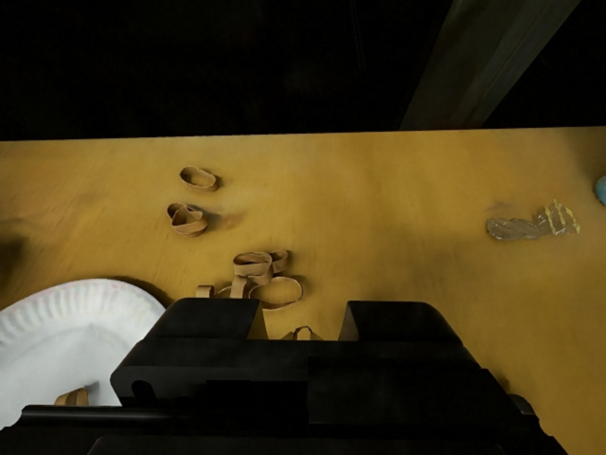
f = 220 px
need distance the brown rubber band at column 205, row 190 to the point at column 315, row 167
(Unit: inches)
Answer:
Somewhere around 5.6 inches.
Would you say the brown rubber band at column 205, row 190 or the oval rubber band at column 282, row 279 is farther from the camera?
Answer:
I think the brown rubber band.
What depth does the camera see the point at column 89, row 401 at? (Unit: inches)
Answer:
Roughly 6.9 inches from the viewpoint.
Is the point at column 361, row 258 in excess of 20 inches from the lens? True or false?
Answer:
False
